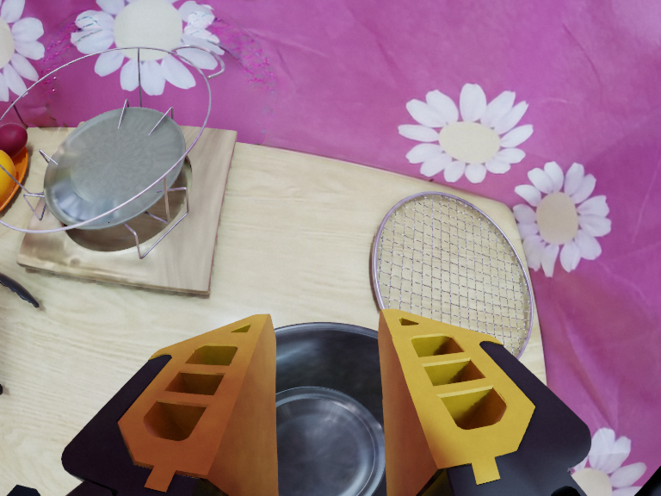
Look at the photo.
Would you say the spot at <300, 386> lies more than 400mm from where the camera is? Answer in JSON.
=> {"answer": false}
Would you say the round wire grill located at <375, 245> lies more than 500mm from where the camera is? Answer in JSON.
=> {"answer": false}
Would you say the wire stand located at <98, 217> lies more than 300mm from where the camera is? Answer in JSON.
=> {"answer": false}
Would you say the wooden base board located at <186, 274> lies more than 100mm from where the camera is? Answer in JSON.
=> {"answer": true}
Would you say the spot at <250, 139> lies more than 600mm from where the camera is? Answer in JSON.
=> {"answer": false}
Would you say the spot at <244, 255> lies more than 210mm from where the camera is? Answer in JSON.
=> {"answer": true}
